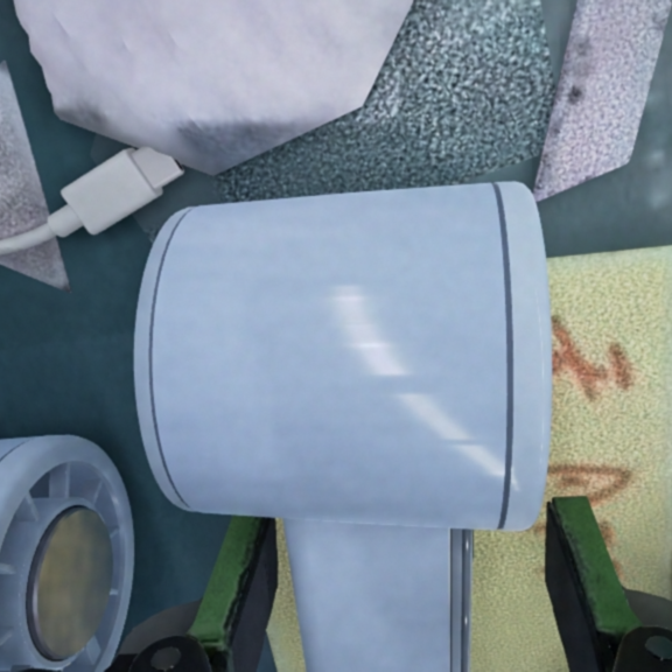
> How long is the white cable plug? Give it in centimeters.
2.9
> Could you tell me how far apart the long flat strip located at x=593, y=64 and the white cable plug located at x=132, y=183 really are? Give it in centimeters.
9.1
